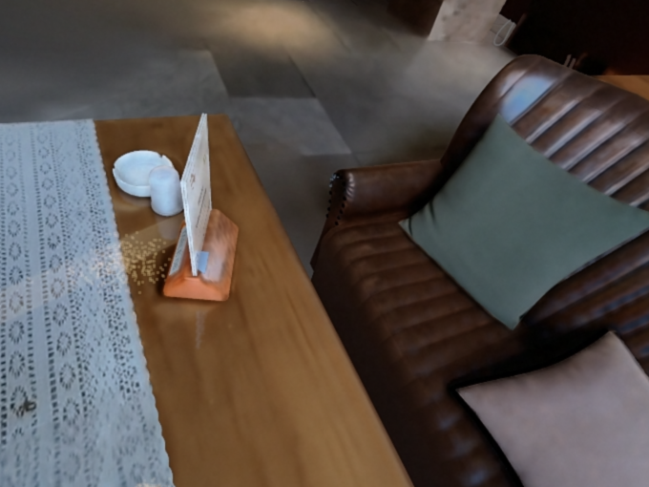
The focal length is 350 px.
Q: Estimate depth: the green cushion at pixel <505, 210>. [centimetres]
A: Roughly 91.4 cm
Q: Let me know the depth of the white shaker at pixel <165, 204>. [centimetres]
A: Roughly 51.6 cm
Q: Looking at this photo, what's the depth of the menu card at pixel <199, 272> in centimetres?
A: Roughly 43.5 cm
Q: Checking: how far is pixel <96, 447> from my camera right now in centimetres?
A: Roughly 33.3 cm
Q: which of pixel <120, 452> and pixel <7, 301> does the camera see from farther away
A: Pixel <7, 301>
